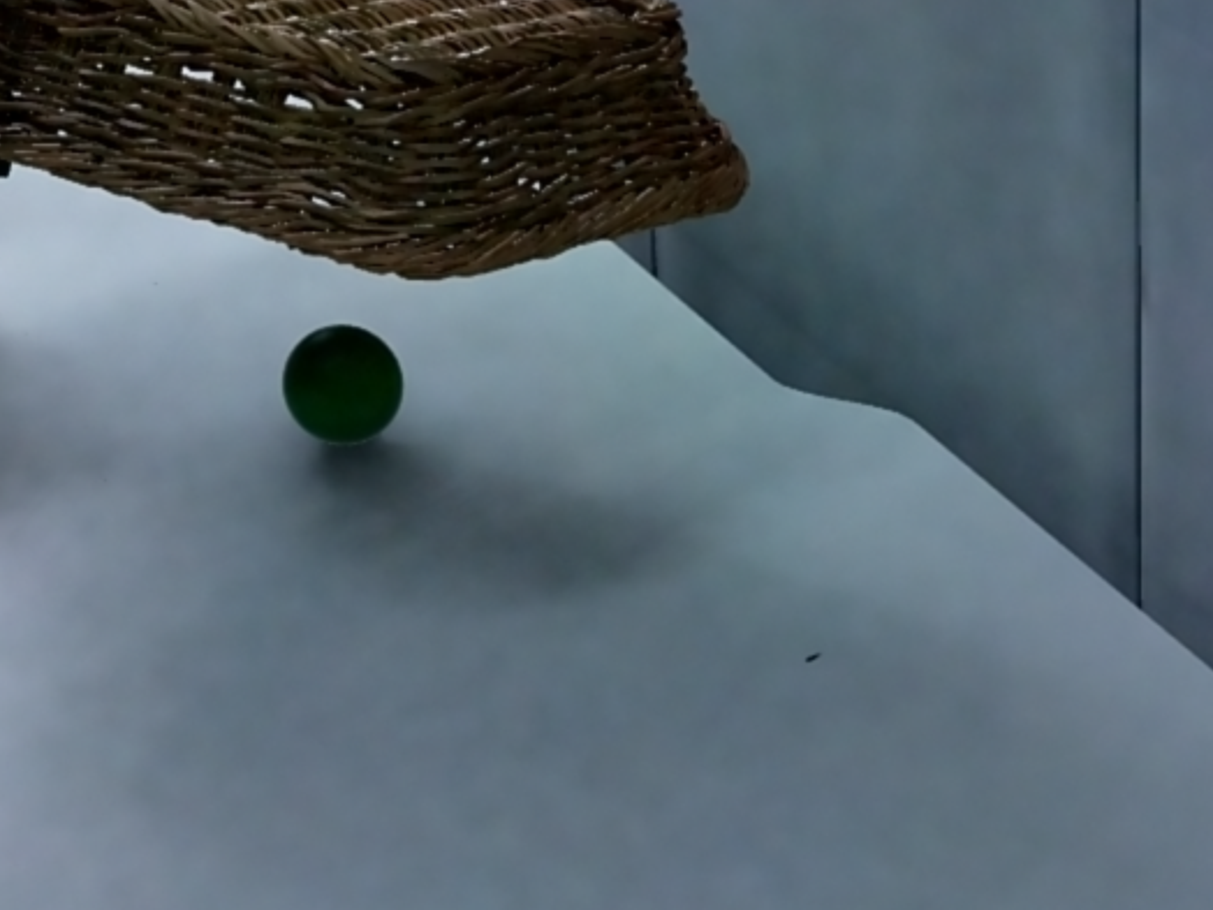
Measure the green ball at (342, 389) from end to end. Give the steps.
Real size: about 4.4 cm
Edge pixels: (342, 324), (342, 444)
Size in pixels = 444 - 324 = 120 px
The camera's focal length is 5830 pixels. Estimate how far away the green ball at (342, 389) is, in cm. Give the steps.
Depth = focal length * real size / size in pixels = 5830 * 4.4 / 120 = 213.8 cm
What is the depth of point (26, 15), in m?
2.043
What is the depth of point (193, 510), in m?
2.097
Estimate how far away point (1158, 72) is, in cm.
195.9
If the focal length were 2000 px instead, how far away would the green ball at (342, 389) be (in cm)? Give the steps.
Depth = focal length * real size / size in pixels = 2000 * 4.4 / 120 = 73.3 cm
